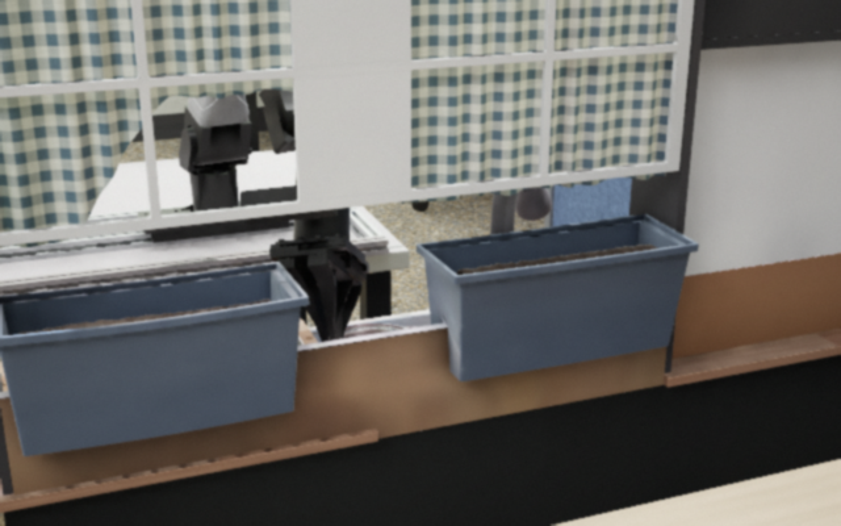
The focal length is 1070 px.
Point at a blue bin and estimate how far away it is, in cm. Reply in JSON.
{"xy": [167, 359], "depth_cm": 89.1}
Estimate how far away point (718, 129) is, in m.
1.097
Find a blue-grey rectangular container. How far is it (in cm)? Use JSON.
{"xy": [553, 321], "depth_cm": 102.2}
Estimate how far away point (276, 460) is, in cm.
100.6
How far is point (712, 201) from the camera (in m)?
1.126
